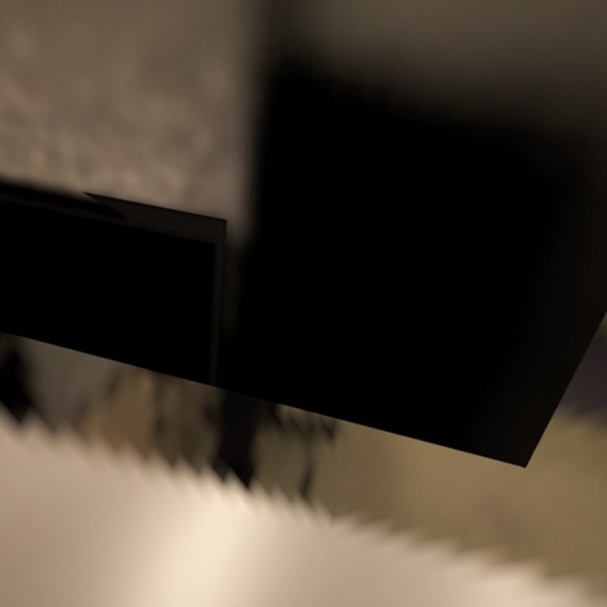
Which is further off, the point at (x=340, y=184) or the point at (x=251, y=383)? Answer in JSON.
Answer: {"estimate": "point at (x=251, y=383)"}
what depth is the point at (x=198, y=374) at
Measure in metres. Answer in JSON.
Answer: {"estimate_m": 2.29}
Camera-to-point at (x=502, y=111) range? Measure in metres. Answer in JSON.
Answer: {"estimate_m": 1.48}
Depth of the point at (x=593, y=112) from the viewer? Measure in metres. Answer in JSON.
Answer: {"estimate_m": 1.43}
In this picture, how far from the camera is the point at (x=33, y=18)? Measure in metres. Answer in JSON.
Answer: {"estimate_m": 1.72}
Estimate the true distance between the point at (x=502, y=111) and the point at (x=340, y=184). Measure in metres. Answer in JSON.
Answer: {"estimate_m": 0.68}
